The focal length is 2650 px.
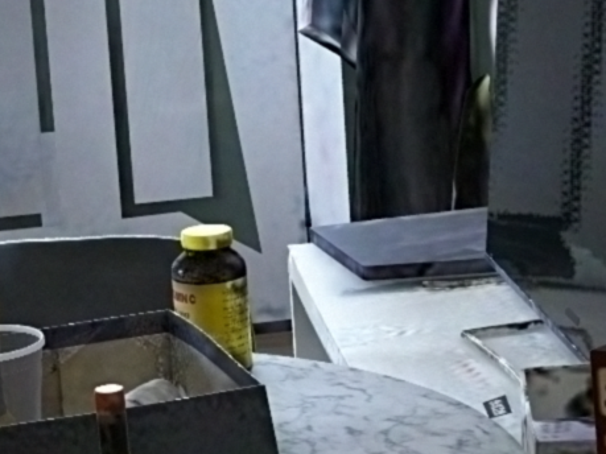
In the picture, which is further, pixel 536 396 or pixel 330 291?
pixel 330 291

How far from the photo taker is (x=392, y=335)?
347.3 cm

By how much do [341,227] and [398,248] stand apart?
0.554 ft

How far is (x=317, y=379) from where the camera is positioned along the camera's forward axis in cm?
284.4

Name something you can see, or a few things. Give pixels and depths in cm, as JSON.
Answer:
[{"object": "shut laptop", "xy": [423, 247], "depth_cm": 382.8}]

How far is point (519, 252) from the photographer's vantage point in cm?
348.1

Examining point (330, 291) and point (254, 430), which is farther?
point (330, 291)

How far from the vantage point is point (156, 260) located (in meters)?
3.314

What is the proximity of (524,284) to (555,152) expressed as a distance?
23.4 cm

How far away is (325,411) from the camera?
273.5 cm

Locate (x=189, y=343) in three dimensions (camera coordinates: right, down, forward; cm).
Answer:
(-11.4, 11.7, 265.5)

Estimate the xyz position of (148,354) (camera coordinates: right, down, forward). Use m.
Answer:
(-0.157, 0.130, 2.703)

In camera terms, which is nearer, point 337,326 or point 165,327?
point 165,327

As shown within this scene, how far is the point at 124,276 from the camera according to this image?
3.320 meters

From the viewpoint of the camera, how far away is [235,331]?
2.843 metres

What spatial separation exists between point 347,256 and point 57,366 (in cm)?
118.1

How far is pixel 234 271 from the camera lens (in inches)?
111.48

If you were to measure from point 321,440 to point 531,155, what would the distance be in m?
0.873
